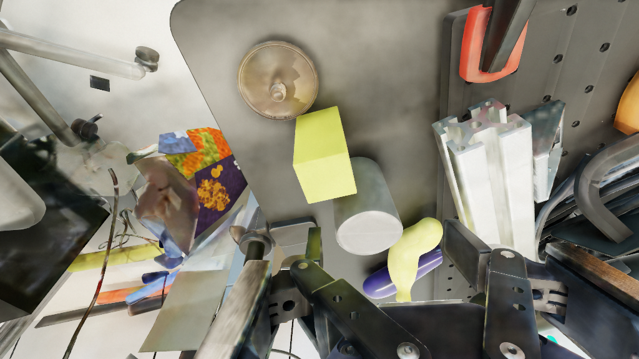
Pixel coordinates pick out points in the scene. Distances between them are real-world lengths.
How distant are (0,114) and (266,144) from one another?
1.277 meters

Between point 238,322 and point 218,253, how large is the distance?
83.1 centimetres

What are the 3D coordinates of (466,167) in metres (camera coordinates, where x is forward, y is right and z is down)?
(0.159, 0.086, -0.007)

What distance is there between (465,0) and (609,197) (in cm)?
22.3

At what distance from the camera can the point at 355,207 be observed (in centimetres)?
16.9

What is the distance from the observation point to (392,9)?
15.3 centimetres

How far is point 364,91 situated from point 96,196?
1384 mm

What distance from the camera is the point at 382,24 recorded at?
0.158 metres

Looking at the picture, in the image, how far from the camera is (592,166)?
181 millimetres

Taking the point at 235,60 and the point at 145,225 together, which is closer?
the point at 235,60

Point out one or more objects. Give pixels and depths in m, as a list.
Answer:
- grey cylinder (372,219): 0.170 m
- yellow banana (404,278): 0.255 m
- yellow block (324,131): 0.163 m

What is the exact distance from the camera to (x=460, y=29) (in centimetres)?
15.0

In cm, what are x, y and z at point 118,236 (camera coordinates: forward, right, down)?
(130.7, -97.0, 27.6)

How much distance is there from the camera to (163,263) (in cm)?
113.0

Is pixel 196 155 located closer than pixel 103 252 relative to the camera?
Yes

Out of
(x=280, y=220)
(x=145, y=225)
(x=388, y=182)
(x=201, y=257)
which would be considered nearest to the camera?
(x=388, y=182)

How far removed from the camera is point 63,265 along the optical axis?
973 mm

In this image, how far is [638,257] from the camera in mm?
218
